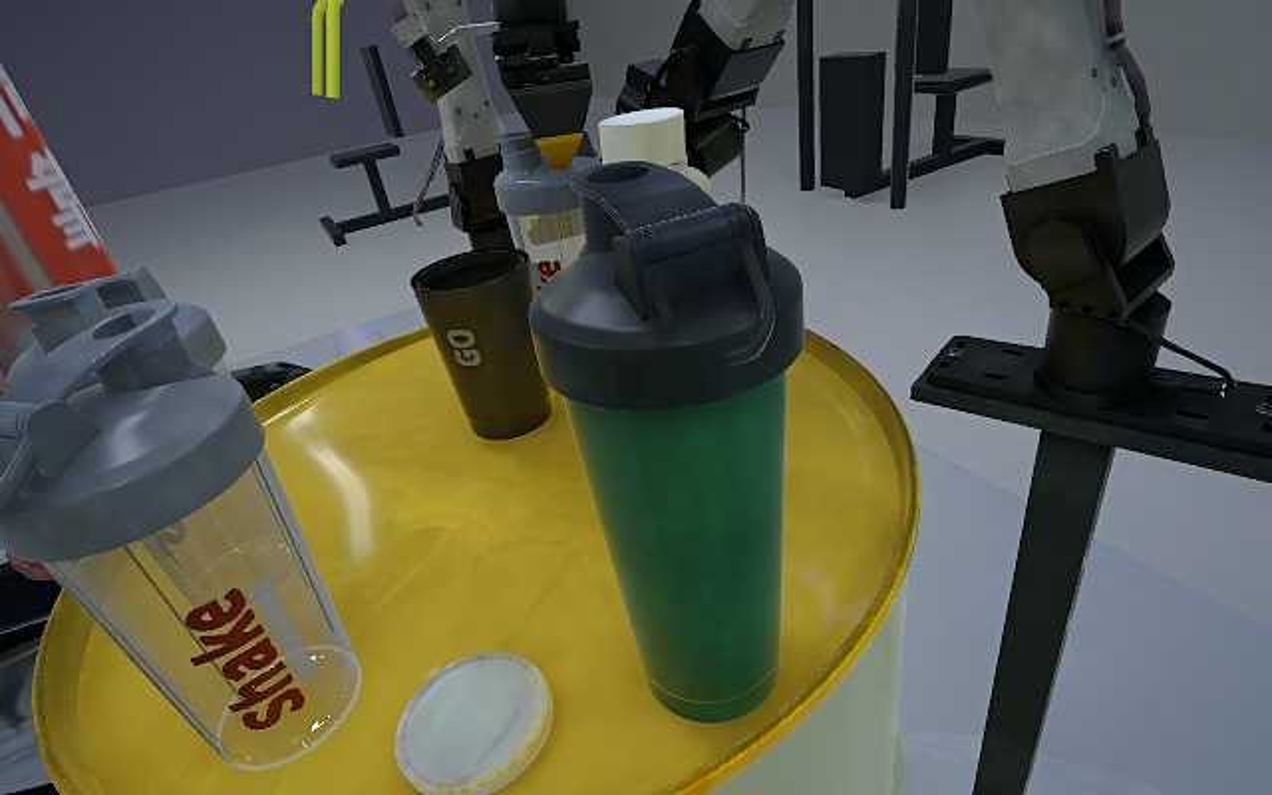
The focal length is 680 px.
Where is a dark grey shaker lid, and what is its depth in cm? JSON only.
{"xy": [636, 340], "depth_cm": 19.5}
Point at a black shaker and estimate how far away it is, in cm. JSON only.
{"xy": [466, 285], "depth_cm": 54.6}
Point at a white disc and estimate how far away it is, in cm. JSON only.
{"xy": [470, 710], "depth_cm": 32.0}
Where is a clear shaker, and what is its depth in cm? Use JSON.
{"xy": [138, 476], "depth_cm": 23.0}
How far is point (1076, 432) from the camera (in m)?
0.437
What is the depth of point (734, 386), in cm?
20.3
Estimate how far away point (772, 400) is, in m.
0.226
